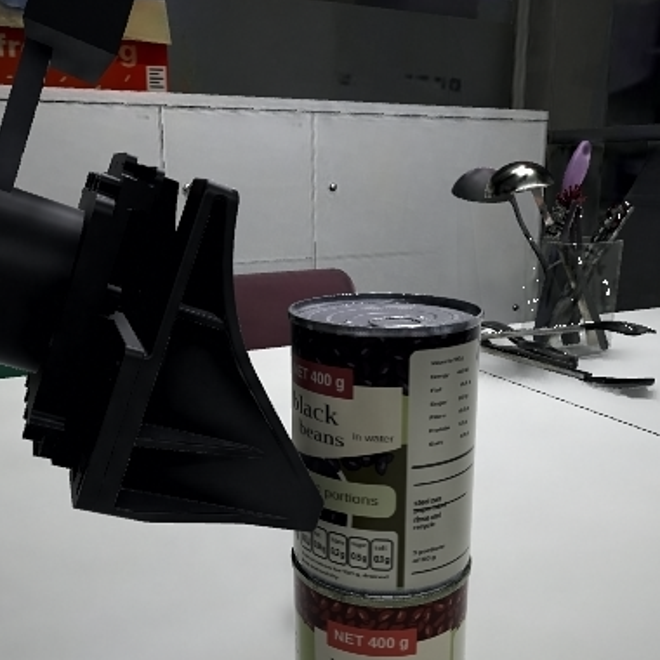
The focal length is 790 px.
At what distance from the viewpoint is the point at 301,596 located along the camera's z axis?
0.31 meters

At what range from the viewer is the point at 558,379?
1.02 meters

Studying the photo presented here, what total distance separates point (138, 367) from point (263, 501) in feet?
0.23

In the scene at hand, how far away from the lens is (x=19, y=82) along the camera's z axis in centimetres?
24.0

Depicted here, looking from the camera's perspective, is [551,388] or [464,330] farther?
[551,388]

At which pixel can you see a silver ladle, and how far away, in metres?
(534, 178), 0.995 metres

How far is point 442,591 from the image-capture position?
0.976ft

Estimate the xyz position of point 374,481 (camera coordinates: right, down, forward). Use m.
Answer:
(0.016, 0.055, 0.283)

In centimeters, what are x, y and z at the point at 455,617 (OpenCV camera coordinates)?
(5.0, 11.3, 30.8)

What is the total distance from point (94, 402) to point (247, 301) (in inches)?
57.47

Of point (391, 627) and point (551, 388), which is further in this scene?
point (551, 388)

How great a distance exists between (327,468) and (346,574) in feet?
0.14

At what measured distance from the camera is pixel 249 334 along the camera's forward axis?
1725 mm

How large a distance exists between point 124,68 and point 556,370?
1305 mm

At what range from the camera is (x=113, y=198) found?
236mm

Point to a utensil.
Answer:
(605,230)

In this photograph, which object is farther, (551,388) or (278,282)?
(278,282)

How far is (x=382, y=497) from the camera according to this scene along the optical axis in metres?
0.28

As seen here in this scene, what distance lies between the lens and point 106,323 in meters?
0.25
